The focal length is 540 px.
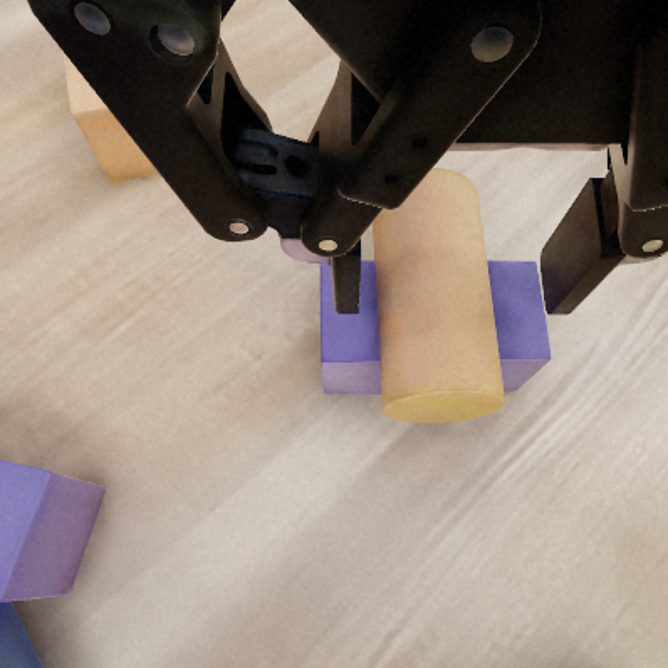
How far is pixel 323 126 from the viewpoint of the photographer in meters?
0.115

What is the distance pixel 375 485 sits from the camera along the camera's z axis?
0.640 feet

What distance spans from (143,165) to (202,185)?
0.159 m

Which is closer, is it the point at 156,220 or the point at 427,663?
the point at 427,663

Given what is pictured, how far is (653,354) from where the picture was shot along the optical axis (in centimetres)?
21.4

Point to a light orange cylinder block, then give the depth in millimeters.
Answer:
(432, 378), 151 millimeters

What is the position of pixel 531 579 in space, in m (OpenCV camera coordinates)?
(0.070, 0.087, 0.182)

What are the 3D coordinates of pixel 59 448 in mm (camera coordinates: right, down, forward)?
(-101, 43, 202)

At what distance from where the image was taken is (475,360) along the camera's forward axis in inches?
6.02

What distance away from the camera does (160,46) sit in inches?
2.99

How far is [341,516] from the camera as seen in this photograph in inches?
7.52

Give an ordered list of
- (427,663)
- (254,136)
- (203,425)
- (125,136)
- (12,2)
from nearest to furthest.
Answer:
(254,136) → (427,663) → (203,425) → (125,136) → (12,2)

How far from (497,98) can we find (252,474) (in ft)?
0.503

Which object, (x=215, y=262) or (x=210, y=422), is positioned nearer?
(x=210, y=422)

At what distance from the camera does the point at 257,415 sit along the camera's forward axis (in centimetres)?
20.6

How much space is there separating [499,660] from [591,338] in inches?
5.01

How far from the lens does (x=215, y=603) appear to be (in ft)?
0.593

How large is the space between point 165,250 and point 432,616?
0.177 m
